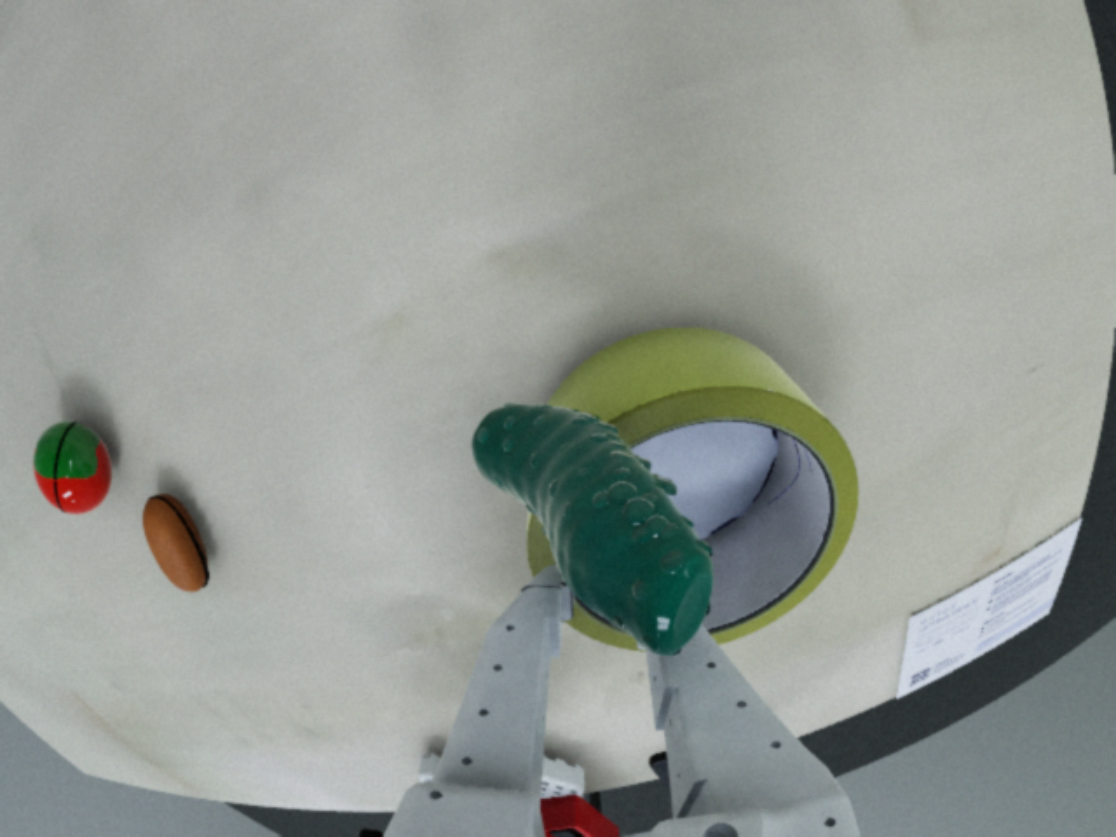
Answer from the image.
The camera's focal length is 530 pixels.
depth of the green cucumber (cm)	7
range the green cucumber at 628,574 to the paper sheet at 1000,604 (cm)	33
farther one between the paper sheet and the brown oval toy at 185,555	paper sheet
